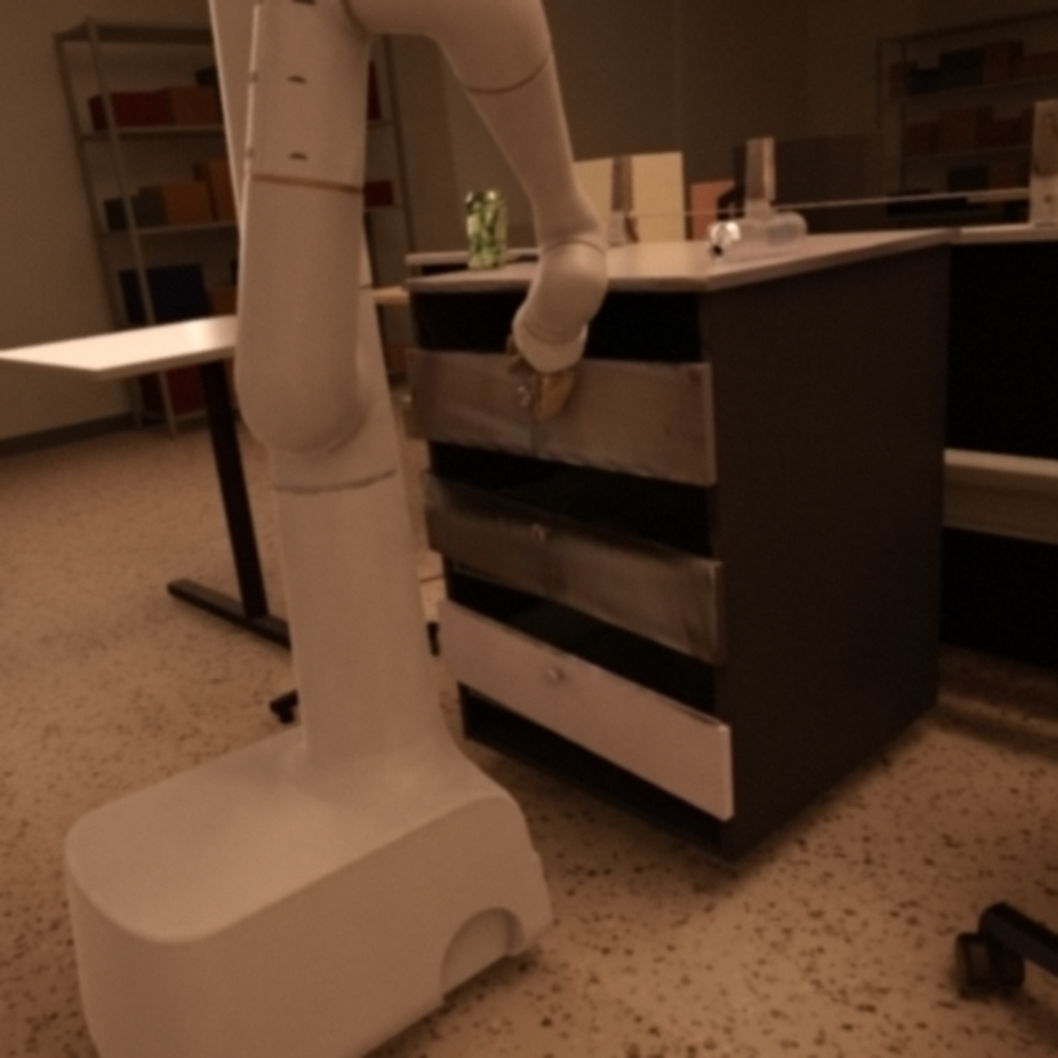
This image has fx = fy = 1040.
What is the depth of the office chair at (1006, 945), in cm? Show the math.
True span ≈ 9.7 cm
Endpoints: (1006, 903), (1006, 988)
Span in pixels = 988 - 903 = 85 px
Depth = focal length · true span / span in pixels = 1040 · 9.7 / 85 = 118.7 cm
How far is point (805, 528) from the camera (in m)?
1.439
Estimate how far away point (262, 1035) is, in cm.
109.2
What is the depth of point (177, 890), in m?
1.115
